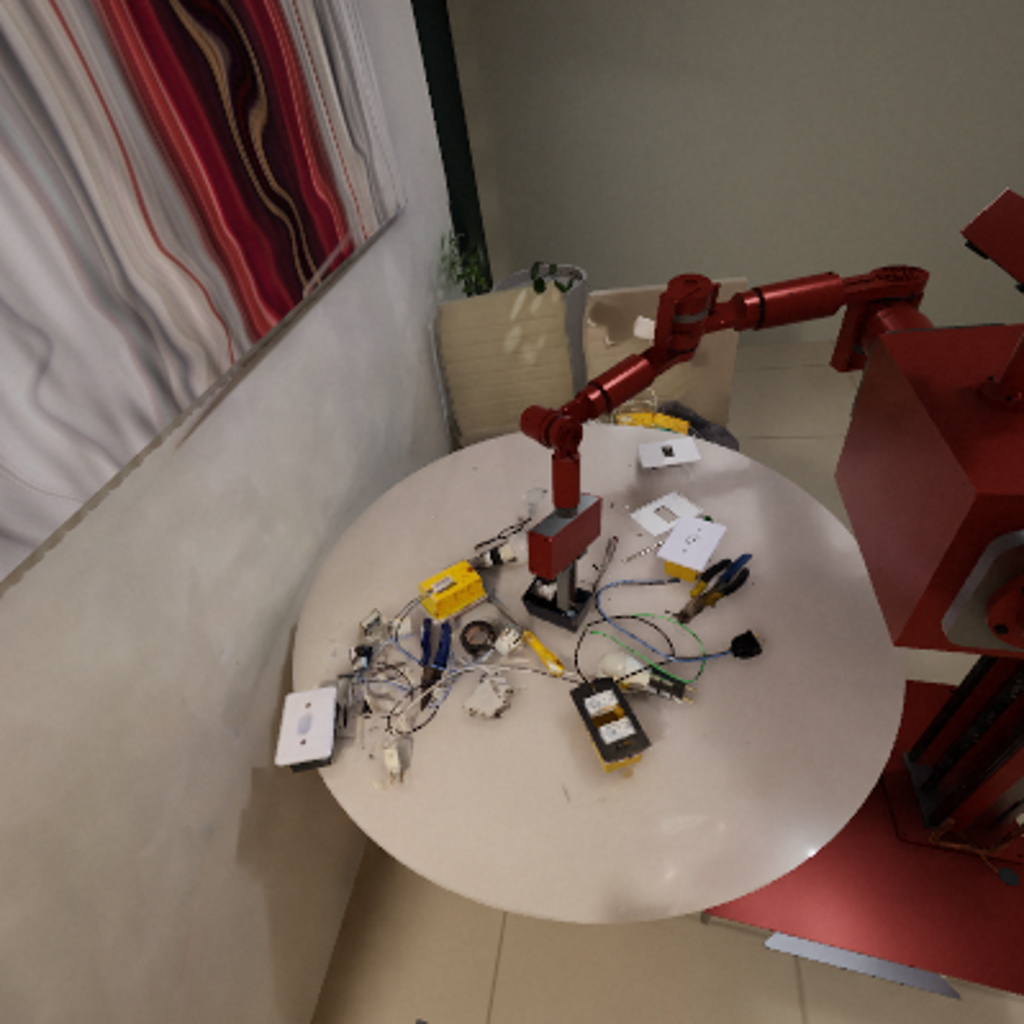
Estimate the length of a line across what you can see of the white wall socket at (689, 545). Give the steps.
Actual size ≈ 11.9 cm
Edges: (672, 577), (703, 521)
Size in the image = √((703 − 672)² + (577 − 521)²) = 64 px
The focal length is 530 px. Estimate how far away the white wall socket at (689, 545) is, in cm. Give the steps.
Depth = focal length × actual size / size in the image = 530 × 11.9 / 64 = 98.5 cm
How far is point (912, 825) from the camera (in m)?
1.028
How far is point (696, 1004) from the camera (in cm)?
110.2
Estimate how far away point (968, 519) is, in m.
0.465
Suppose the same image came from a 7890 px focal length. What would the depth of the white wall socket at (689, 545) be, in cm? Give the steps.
Depth = focal length × actual size / size in the image = 7890 × 11.9 / 64 = 1467.0 cm
